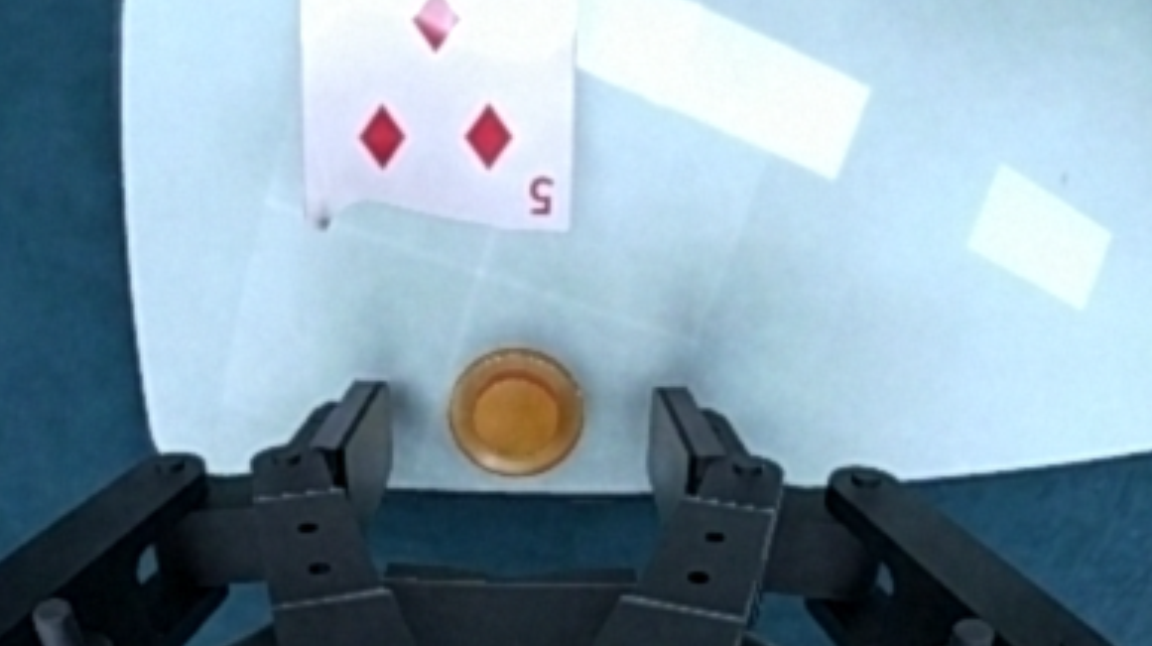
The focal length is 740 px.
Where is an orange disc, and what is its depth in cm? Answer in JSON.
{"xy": [516, 436], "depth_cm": 15.6}
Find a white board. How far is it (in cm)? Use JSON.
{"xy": [977, 215], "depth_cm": 15.6}
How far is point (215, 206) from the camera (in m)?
0.149
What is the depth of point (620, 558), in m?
0.177
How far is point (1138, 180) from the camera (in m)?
0.156
